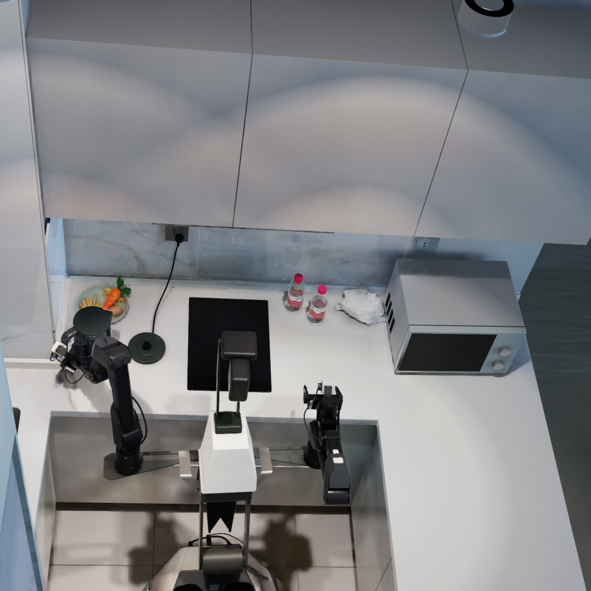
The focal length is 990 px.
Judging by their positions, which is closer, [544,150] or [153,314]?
[544,150]

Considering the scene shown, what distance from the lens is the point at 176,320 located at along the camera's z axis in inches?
150.85

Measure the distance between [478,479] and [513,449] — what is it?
19.8 centimetres

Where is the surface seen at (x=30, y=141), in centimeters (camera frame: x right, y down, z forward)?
(-74.1, -43.1, 278.0)

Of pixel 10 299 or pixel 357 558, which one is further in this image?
pixel 357 558

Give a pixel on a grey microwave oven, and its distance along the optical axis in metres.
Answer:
(445, 309), 3.658 metres

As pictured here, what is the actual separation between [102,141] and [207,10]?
484 mm

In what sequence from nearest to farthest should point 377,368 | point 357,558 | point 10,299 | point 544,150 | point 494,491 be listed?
point 544,150 < point 10,299 < point 494,491 < point 377,368 < point 357,558

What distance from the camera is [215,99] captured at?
2.791 meters

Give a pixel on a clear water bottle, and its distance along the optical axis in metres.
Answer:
(316, 311), 3.821 metres

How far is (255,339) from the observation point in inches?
124.76

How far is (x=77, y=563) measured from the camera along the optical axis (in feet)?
13.298

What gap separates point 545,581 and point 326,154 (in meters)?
1.618

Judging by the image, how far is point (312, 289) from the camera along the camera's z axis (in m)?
3.988

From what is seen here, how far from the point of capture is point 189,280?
3911 mm

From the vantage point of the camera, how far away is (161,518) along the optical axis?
13.852ft

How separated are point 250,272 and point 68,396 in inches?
33.77

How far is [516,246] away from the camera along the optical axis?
3862mm

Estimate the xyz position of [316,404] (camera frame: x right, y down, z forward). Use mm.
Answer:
(72, 370, 3384)
